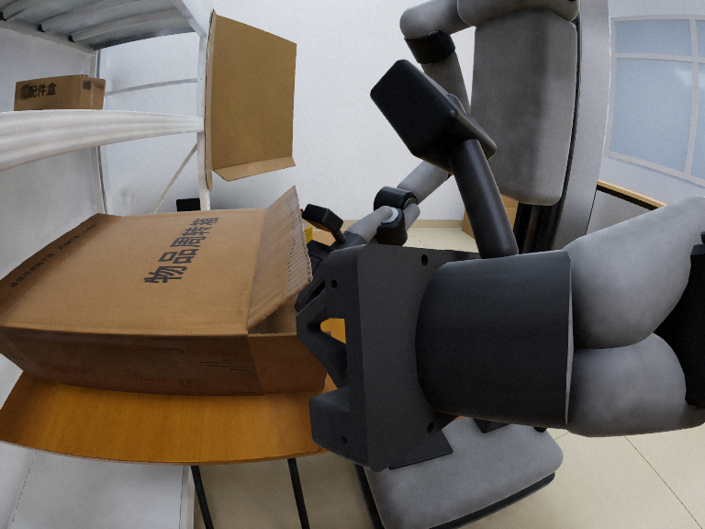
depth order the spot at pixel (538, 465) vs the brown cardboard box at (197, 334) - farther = spot at pixel (538, 465)
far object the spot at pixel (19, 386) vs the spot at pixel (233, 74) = spot at pixel (233, 74)
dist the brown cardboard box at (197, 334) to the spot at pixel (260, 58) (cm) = 143.5
